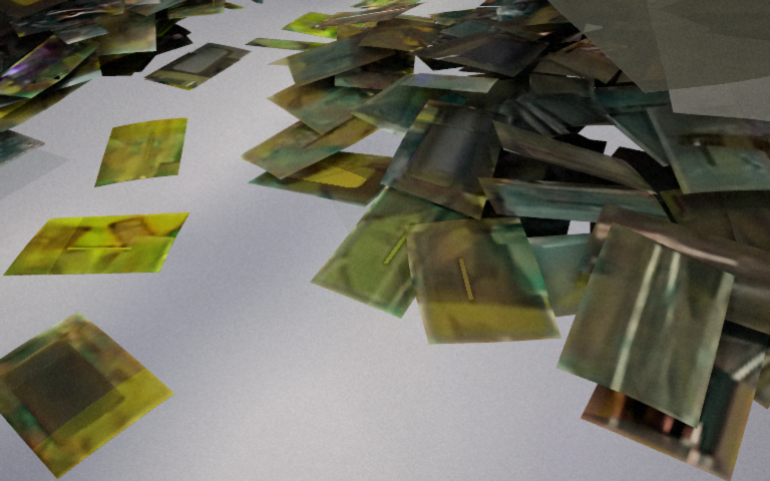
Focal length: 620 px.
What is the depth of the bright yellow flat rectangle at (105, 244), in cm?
17.8
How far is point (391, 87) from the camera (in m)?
0.211
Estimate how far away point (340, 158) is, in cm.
19.8
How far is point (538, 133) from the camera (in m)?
0.190
